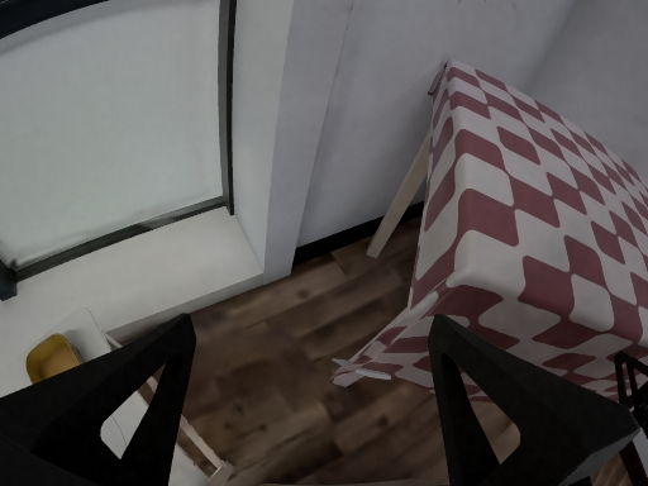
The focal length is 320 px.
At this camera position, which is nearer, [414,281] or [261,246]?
[414,281]

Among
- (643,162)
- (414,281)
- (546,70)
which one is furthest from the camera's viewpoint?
(546,70)

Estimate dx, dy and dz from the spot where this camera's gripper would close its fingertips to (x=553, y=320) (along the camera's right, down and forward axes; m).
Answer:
(0.276, 0.061, 0.192)

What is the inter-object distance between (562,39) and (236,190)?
1.29 meters

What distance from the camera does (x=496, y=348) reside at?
0.248 ft

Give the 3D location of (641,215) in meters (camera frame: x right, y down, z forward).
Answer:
(0.723, -0.062, 0.473)

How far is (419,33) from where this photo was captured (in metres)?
0.56

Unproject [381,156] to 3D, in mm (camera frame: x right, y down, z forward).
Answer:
(165, -248, 886)

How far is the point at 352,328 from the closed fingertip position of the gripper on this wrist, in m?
0.98

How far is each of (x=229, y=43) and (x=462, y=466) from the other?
0.78m

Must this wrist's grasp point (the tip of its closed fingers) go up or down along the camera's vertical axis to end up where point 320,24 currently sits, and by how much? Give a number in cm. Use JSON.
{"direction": "up", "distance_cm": 37.4}

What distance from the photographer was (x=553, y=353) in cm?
36.6

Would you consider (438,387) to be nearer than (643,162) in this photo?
Yes

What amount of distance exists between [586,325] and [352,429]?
0.77 meters

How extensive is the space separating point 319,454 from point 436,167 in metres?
0.82

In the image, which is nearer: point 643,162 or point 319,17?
point 319,17

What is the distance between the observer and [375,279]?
1178 millimetres

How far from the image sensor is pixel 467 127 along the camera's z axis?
43.5 cm

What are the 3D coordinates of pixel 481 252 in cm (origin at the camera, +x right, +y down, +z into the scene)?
(15.7, 0.9, 29.4)

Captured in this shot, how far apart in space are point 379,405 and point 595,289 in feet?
2.55

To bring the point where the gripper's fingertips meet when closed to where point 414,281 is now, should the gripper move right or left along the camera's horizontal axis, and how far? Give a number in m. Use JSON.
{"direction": "right", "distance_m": 0.112}

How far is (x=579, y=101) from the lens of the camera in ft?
2.69

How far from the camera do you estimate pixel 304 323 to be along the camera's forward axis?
1029 millimetres

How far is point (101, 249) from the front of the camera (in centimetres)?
92.6

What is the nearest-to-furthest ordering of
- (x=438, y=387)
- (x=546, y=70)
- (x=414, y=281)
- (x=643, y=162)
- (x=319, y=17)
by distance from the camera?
1. (x=438, y=387)
2. (x=414, y=281)
3. (x=319, y=17)
4. (x=643, y=162)
5. (x=546, y=70)

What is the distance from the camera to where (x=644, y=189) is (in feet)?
1.91

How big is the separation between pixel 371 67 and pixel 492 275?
50.7cm
